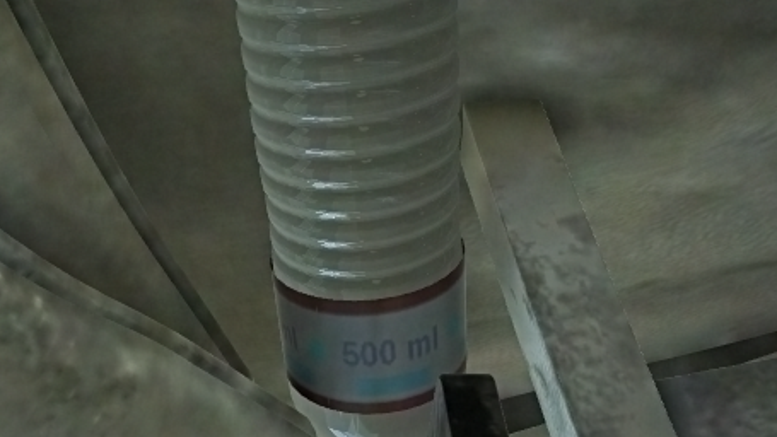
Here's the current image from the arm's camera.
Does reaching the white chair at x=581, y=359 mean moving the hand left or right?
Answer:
right
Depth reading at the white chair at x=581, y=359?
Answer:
around 10.3 inches
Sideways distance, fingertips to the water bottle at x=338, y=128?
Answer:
1.2 inches to the right
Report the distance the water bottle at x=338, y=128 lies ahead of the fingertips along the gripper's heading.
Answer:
around 4.7 inches
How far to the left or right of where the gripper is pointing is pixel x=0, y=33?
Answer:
1.7 inches to the left
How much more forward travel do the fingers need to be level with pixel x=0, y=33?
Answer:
around 3.6 inches
